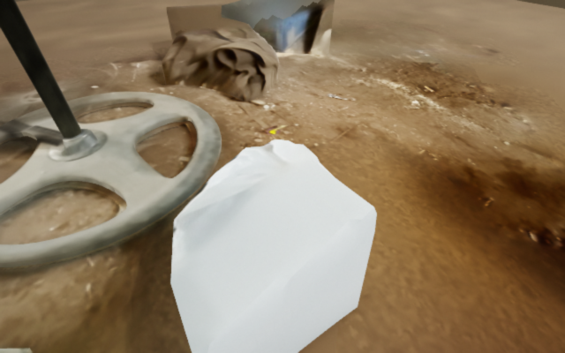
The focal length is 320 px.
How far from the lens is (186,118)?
644 mm

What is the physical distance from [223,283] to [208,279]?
15 mm

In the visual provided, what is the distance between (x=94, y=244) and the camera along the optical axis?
398 millimetres

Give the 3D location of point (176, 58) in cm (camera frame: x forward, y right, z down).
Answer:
(79.8, -26.6, -29.5)

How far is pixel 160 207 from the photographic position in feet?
1.46

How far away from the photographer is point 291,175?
31.9 centimetres

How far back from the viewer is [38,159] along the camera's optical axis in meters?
0.52

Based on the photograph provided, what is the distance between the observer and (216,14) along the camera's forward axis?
96.0 cm

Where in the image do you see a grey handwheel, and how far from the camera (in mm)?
[102, 153], 526 mm

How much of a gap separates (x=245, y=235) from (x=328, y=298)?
97 millimetres

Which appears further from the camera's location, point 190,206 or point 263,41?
point 263,41

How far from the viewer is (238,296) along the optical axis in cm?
23.4

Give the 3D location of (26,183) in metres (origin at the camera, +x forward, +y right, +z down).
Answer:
(0.480, -0.385, 0.010)

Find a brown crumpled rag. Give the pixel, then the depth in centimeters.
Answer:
[230,53], 74.8 centimeters

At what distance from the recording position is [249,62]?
0.74 metres

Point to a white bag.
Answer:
(257, 266)

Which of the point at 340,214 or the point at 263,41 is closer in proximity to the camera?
the point at 340,214

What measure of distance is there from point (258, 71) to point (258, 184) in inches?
19.08

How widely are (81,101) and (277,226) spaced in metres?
0.64
